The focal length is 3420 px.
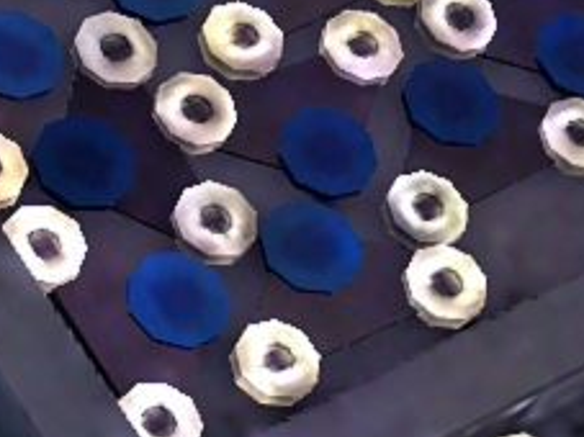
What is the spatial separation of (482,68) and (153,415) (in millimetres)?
96

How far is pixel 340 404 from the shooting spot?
0.523 m

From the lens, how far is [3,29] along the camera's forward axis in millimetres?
547

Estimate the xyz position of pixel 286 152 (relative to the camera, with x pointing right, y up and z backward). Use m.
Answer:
(-0.001, 0.011, -0.552)

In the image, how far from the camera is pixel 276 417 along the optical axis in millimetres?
529

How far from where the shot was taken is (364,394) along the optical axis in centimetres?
52.5

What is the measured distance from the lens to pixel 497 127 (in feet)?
1.867

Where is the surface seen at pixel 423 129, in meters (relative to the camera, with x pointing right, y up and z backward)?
(0.022, 0.015, -0.563)

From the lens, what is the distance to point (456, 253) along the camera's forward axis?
551 millimetres

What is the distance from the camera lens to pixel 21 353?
0.510 metres

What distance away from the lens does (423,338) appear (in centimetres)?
54.5

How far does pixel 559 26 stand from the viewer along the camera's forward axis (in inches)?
22.95

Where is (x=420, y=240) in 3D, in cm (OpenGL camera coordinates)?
(2.1, -0.4, -55.0)
